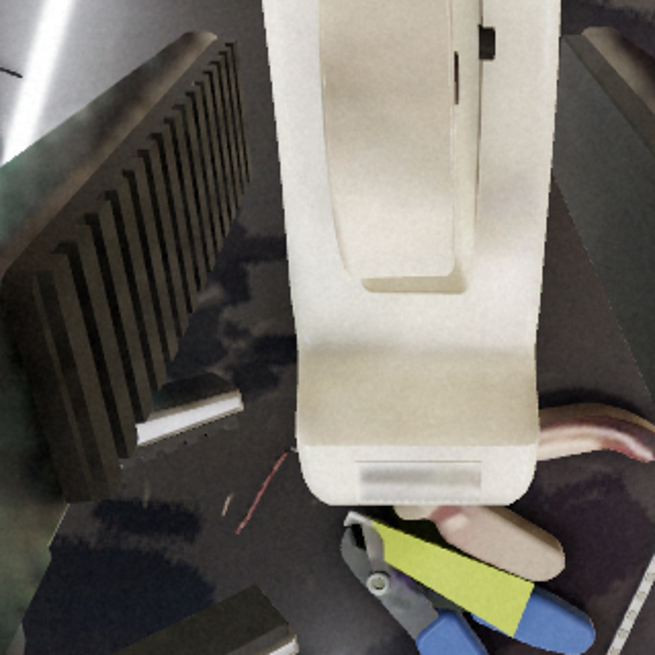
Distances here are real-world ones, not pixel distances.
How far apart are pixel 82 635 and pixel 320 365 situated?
17.4cm

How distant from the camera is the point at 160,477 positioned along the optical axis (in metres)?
0.303

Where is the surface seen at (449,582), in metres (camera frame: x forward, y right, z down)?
(0.289, 0.046, 0.091)

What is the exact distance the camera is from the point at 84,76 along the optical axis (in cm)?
26.7

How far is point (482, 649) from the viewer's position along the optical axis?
0.300 m

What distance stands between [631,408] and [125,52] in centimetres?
22.1

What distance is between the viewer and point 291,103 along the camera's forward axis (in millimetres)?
179

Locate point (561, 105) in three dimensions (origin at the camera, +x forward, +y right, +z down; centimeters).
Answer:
(9.8, 3.2, -3.0)

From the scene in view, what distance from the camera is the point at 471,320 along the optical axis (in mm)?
213

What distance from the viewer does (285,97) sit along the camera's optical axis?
0.586 feet

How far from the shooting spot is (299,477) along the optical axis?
0.978 feet

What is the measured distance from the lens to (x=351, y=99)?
12.7cm

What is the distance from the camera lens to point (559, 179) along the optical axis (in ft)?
0.334

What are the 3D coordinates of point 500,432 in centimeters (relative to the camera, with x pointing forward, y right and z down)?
(18.7, 4.3, 2.5)

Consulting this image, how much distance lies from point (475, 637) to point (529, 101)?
0.213 metres

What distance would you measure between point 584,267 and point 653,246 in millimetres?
214
